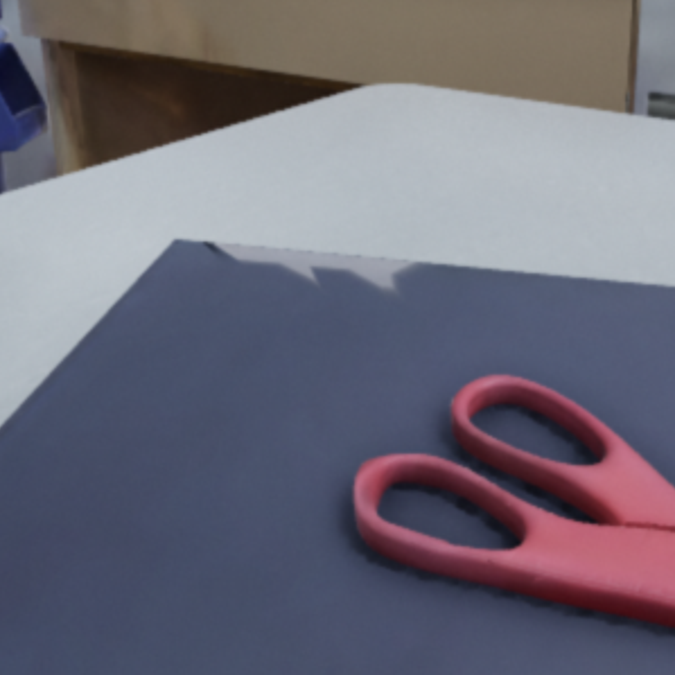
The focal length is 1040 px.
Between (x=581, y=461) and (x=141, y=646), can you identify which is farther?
(x=581, y=461)

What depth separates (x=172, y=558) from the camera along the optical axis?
250 mm

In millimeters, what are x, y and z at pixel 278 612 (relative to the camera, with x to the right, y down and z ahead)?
(-13, 59, 234)

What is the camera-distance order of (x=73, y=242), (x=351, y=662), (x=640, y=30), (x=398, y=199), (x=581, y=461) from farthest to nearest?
(x=640, y=30) → (x=398, y=199) → (x=73, y=242) → (x=581, y=461) → (x=351, y=662)

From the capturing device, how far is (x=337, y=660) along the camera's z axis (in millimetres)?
222

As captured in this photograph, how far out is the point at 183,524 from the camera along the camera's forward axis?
0.260 metres

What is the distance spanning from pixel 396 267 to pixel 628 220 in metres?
0.189

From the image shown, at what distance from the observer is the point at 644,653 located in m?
0.218

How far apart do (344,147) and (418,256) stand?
186 mm

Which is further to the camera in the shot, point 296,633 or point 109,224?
point 109,224

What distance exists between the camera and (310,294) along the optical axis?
0.347m

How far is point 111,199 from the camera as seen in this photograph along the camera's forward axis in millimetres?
552

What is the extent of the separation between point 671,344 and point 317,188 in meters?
0.286

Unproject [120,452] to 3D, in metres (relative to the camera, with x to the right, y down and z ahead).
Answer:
(-0.059, 0.031, 0.285)

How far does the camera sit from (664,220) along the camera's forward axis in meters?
0.498

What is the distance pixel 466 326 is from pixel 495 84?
64.2cm

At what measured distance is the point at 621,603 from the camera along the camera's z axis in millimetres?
222

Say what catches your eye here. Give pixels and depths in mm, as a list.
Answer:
- red handled scissors [651,567]: 225 mm
